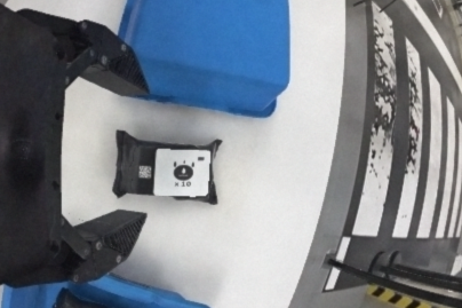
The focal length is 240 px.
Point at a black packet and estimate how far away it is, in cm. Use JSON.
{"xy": [178, 163], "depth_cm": 26.1}
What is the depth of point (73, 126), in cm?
25.7
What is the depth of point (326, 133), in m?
0.40
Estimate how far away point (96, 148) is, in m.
0.27
